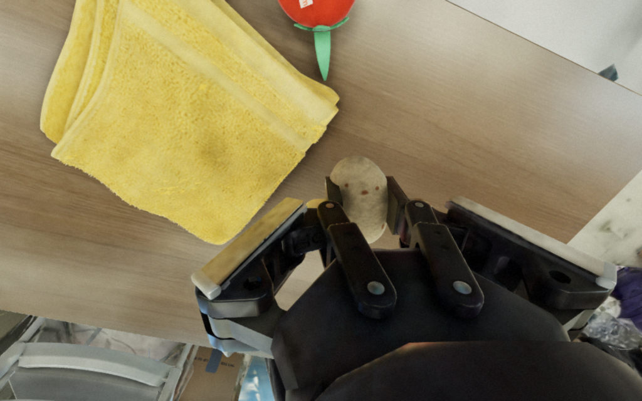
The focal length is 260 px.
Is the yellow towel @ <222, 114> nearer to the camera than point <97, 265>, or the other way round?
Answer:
The yellow towel @ <222, 114> is nearer.
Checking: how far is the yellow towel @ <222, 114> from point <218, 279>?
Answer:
~153 mm
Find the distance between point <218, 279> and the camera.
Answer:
Estimated at 76 mm.
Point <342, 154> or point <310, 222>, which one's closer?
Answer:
Point <310, 222> is the nearer one.
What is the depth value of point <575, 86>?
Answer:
205 mm.
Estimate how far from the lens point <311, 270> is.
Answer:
Looks like 294 mm.
